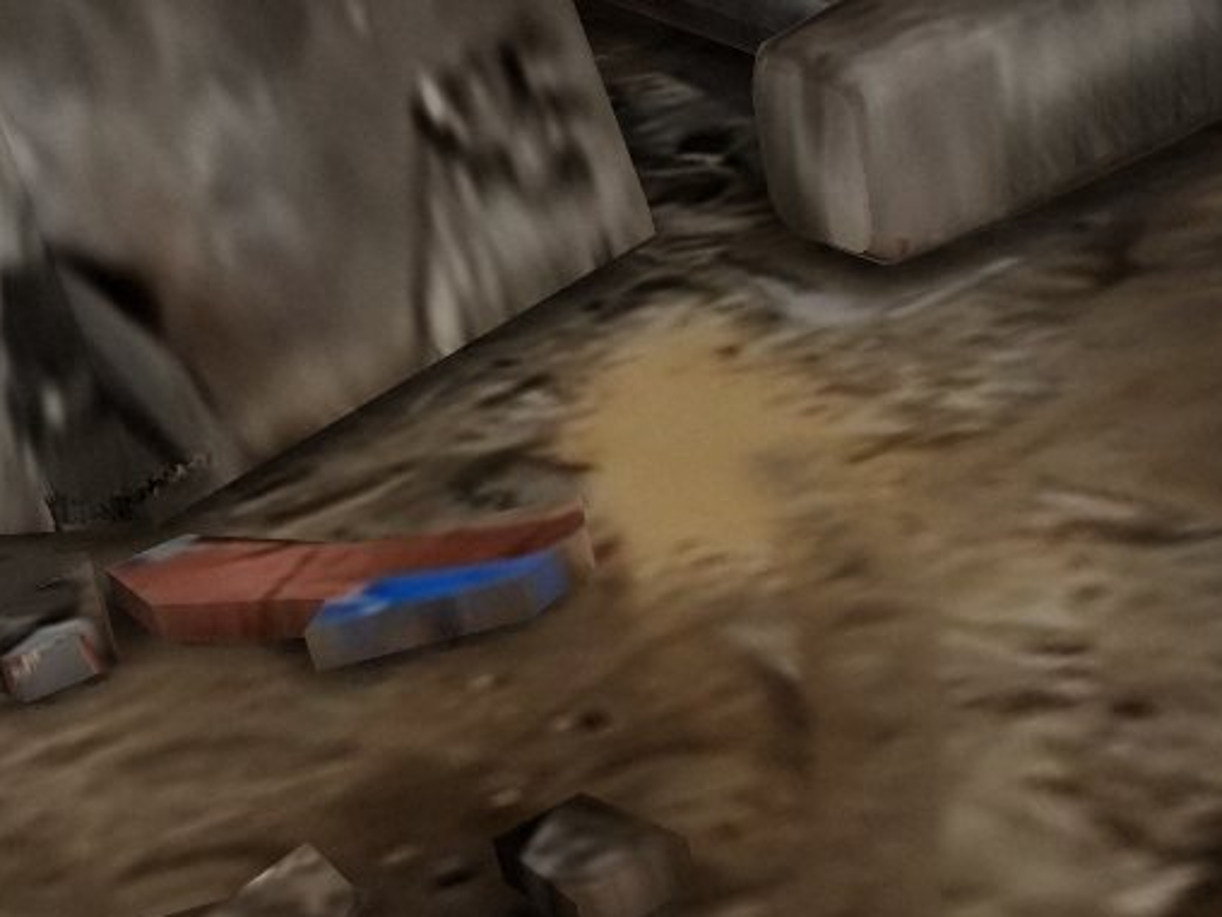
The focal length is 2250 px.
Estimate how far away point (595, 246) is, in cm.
35.0
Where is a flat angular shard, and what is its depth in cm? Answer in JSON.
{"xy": [282, 915], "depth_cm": 23.0}
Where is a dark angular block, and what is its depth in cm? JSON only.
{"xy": [61, 614], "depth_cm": 29.2}
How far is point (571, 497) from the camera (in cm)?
28.7
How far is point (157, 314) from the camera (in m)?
0.312
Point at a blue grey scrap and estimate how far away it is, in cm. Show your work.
Position in the image: (412, 598)
Opposite edges: (130, 615), (593, 568)
Apparent size = √((593 - 130)² + (615 - 568)²) = 465 px
Real size ≈ 6.2 cm
Depth = focal length · real size / apparent size = 2250 · 6.2 / 465 = 30.0 cm
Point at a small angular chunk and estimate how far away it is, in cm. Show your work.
Position in the image: (549, 853)
Opposite edges: (530, 899), (656, 824)
Apparent size = √((656 - 530)² + (899 - 824)²) = 147 px
Real size ≈ 1.5 cm
Depth = focal length · real size / apparent size = 2250 · 1.5 / 147 = 23.0 cm
